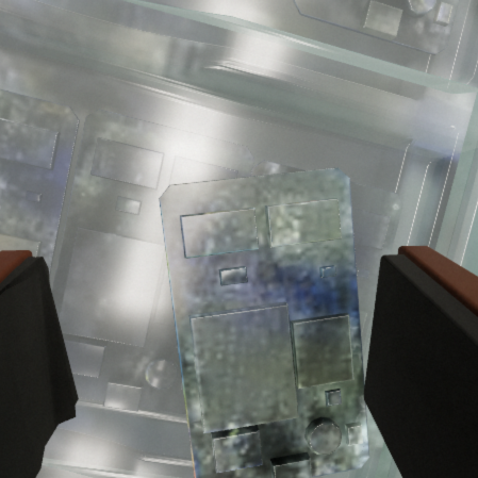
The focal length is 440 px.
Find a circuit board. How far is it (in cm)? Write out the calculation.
Pixel: (244, 379)
Edges: (176, 342), (360, 323)
Size in pixels = √((360 − 176)² + (342 − 323)²) = 185 px
True size ≈ 3.5 cm
Depth = focal length × true size / size in pixels = 440 × 3.5 / 185 = 8.3 cm
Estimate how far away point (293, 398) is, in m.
0.084
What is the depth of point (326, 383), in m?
0.085
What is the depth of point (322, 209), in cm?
8.0
